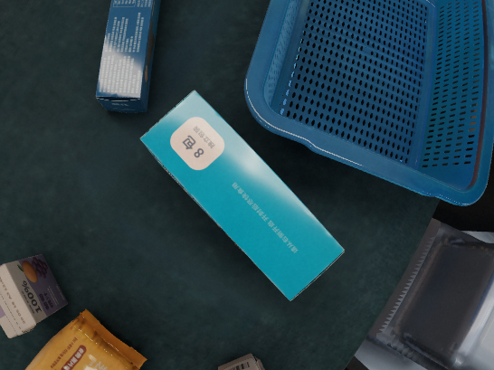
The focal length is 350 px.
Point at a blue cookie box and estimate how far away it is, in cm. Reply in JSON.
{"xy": [261, 199], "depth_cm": 24.4}
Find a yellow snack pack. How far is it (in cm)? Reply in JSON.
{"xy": [97, 369], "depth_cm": 31.8}
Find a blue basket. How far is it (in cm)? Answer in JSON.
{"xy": [474, 183], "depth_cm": 28.2}
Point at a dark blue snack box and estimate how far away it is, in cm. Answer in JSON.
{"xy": [135, 40], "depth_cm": 34.1}
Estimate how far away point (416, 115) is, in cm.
38.6
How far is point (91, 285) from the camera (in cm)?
37.2
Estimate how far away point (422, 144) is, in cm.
37.6
